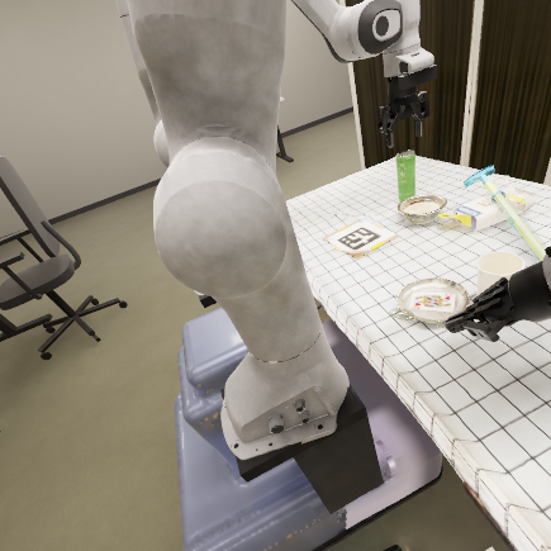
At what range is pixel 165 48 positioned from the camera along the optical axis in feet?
0.801

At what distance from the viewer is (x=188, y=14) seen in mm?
224

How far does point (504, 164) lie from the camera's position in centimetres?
119.4

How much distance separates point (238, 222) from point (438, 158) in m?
1.593

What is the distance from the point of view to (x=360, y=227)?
37.07 inches

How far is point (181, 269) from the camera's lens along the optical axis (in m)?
0.233

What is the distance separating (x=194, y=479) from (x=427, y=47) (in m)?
1.751

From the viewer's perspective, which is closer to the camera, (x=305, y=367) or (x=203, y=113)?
(x=203, y=113)

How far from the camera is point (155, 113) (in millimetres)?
751

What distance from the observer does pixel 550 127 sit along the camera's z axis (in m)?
0.972

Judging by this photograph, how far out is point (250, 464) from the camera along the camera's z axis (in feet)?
1.369

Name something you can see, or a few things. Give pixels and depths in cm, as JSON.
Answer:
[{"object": "playing card", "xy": [418, 298], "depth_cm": 61.1}, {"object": "fiducial marker board", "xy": [366, 238], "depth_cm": 87.6}, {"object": "green drink can", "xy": [402, 167], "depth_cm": 93.7}]

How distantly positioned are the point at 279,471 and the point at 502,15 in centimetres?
160.6

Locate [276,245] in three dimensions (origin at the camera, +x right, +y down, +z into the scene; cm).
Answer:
(0.3, -1.9, 23.6)

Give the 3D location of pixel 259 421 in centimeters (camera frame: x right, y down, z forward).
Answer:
(-2.2, 21.2, 41.7)

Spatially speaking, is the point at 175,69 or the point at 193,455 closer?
the point at 175,69

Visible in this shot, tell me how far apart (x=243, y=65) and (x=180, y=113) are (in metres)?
0.083

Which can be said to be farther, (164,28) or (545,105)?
(545,105)
